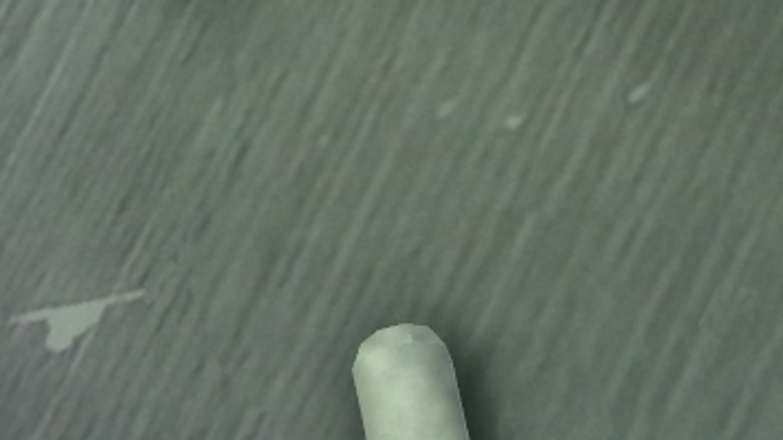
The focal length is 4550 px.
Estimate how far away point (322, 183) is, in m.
0.831
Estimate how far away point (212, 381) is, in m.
0.815
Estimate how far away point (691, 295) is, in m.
0.813
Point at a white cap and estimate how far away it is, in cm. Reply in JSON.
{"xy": [396, 361], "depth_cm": 79.4}
